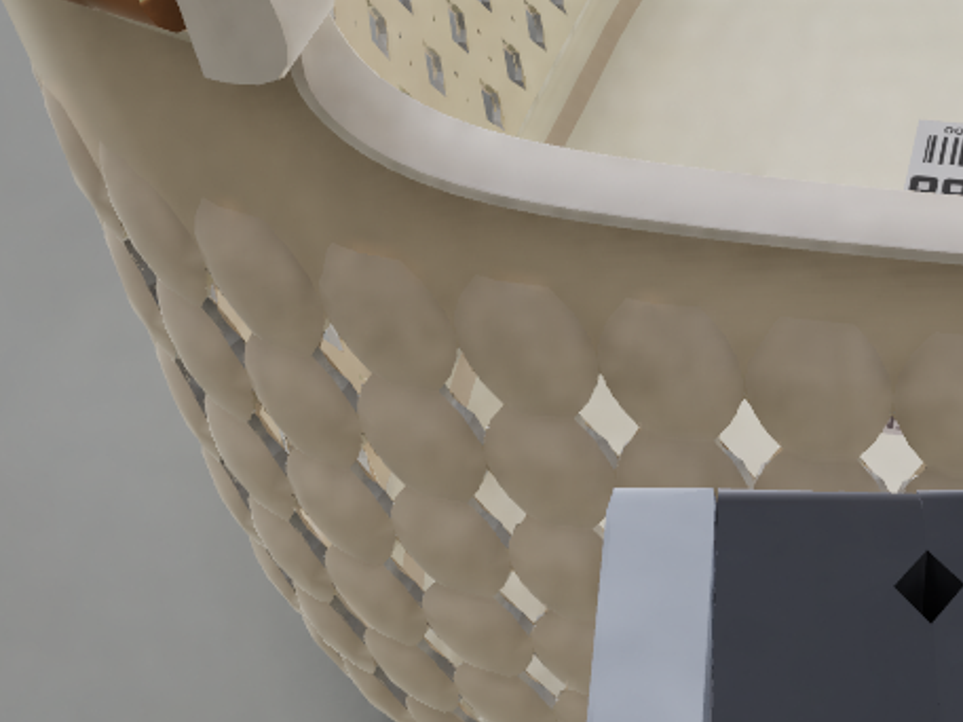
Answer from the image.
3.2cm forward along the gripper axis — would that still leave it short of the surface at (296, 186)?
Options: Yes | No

Yes

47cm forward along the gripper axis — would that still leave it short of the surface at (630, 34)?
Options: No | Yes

No

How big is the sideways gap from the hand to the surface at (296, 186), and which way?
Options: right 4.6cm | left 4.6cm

left 4.6cm

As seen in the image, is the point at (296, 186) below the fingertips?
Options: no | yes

no

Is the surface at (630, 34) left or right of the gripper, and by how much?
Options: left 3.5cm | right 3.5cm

left 3.5cm

